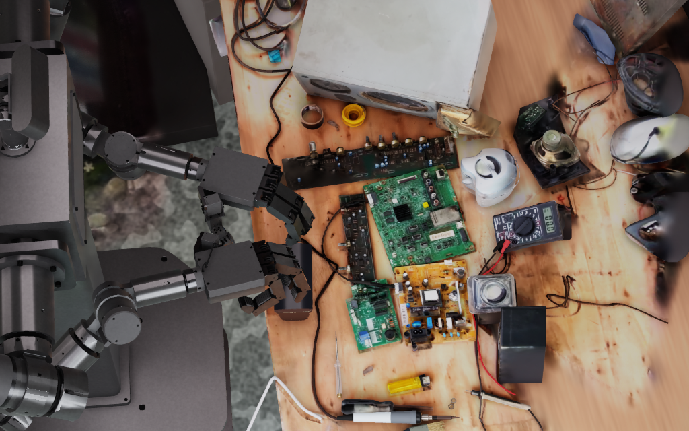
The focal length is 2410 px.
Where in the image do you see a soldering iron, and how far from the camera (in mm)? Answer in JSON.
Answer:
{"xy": [400, 416], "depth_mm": 4304}

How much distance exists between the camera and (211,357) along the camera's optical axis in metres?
4.767

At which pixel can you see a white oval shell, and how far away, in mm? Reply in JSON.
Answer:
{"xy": [625, 142], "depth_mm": 4524}

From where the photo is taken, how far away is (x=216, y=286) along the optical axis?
13.559ft

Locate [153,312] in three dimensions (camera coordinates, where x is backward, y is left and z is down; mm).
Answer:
(-4816, 382, 193)

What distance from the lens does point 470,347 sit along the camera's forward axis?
4.386m

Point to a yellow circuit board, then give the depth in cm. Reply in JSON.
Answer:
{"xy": [426, 292], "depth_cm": 441.6}

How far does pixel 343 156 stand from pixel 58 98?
762mm

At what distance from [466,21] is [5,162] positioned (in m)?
0.958

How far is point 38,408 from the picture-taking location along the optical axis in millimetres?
3817

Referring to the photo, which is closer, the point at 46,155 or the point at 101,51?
the point at 46,155

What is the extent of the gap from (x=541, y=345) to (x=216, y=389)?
799 mm

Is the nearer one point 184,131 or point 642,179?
point 642,179

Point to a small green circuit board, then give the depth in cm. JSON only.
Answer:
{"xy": [367, 313], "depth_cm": 441.2}

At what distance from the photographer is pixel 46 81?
3.823m

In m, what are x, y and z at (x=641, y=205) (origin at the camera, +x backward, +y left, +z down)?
(-4.510, -0.557, -0.018)

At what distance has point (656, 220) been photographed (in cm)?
446.7

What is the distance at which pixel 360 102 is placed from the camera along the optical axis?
15.091 ft

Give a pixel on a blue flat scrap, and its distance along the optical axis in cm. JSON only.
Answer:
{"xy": [603, 48], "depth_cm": 463.4}

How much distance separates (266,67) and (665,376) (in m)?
0.988

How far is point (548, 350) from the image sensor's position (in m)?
4.379
